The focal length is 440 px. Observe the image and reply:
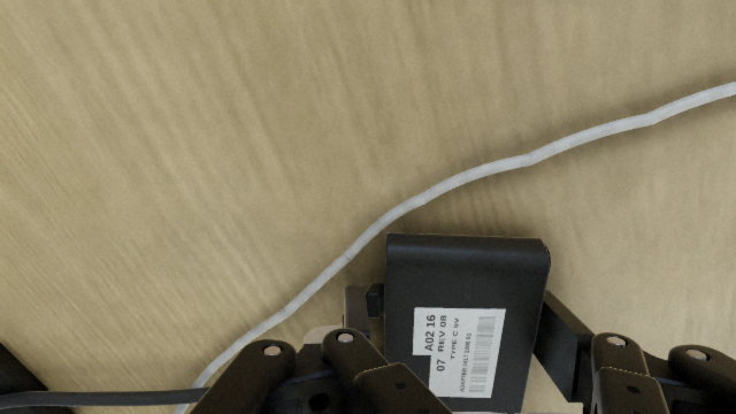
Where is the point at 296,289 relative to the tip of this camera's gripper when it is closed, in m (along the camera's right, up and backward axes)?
(-0.057, 0.006, -0.001)

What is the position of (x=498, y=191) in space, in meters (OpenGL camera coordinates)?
(0.044, 0.005, -0.147)

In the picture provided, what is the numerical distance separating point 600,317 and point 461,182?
8.6 cm

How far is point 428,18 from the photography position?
123mm

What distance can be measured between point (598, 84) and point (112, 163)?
0.512 feet

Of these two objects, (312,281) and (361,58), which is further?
(312,281)

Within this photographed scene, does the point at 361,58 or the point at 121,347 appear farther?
the point at 121,347

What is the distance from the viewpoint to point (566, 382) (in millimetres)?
133

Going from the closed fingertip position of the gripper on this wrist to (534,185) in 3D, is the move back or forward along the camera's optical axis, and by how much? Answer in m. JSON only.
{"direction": "back", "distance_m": 0.023}

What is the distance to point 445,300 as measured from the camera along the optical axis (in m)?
0.15

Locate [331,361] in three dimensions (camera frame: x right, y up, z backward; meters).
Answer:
(-0.009, -0.038, -0.109)

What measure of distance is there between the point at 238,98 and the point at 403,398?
98mm

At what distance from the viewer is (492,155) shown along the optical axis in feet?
0.46

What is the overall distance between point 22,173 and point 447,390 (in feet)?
0.56

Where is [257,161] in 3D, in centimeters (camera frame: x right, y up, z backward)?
(-3.7, 1.5, -14.5)

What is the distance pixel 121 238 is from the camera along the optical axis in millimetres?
161

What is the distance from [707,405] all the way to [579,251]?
5.9 centimetres

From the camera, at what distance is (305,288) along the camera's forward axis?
0.17 m

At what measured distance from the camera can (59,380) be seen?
198 millimetres

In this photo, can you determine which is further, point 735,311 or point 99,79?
point 735,311

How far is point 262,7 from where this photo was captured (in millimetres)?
123

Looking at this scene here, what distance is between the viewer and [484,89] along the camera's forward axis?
131mm

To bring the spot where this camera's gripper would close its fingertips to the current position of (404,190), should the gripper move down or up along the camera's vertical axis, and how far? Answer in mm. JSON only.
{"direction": "up", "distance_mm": 44}

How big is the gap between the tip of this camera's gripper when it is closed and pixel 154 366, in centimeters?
12.9

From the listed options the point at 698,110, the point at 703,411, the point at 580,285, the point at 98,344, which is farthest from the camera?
the point at 98,344

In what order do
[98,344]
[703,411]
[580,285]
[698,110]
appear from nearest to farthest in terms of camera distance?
[703,411], [698,110], [580,285], [98,344]
